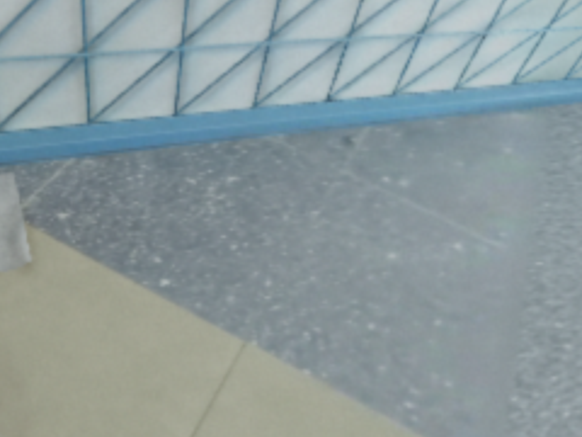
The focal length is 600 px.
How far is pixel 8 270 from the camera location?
2.022 ft

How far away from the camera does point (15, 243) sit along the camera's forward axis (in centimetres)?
63.2

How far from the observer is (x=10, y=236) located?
2.100ft

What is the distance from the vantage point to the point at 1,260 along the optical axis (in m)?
0.621

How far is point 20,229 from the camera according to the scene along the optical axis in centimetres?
64.3

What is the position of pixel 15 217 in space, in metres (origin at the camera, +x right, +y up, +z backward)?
(-0.311, 0.001, -0.655)

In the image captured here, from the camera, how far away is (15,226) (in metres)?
0.647

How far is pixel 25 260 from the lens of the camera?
24.38 inches

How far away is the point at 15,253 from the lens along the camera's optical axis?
62.7cm

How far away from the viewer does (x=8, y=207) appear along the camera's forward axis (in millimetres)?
664
